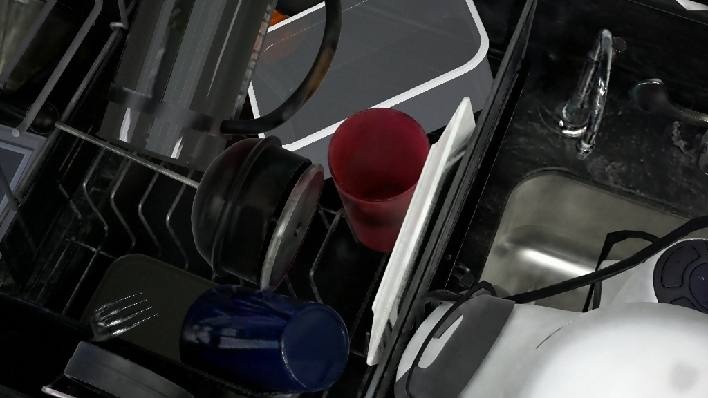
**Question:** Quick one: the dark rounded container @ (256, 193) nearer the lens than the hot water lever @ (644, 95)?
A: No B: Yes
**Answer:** B

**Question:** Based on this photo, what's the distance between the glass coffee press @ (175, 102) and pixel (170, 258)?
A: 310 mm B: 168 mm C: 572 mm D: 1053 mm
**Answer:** B

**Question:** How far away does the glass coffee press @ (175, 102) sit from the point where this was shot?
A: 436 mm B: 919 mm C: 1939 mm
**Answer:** B

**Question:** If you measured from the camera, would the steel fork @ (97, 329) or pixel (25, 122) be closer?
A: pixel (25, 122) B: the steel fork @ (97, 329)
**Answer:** A

